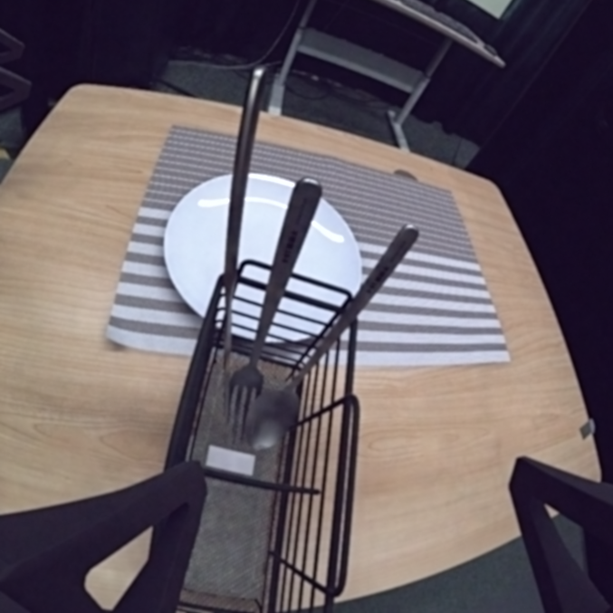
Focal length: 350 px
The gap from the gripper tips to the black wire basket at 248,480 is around 7.9 centimeters.
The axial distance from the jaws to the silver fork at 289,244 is 7.8 centimeters.
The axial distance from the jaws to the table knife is 6.5 centimeters.
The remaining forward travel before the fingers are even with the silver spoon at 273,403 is 13.5 centimeters.
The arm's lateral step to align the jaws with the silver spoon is 5.6 centimeters to the left.
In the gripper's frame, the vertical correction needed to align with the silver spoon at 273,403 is 5.1 centimeters down.
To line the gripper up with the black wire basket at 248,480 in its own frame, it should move 5.1 centimeters to the left and 4.2 centimeters down.
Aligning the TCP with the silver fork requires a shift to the left.
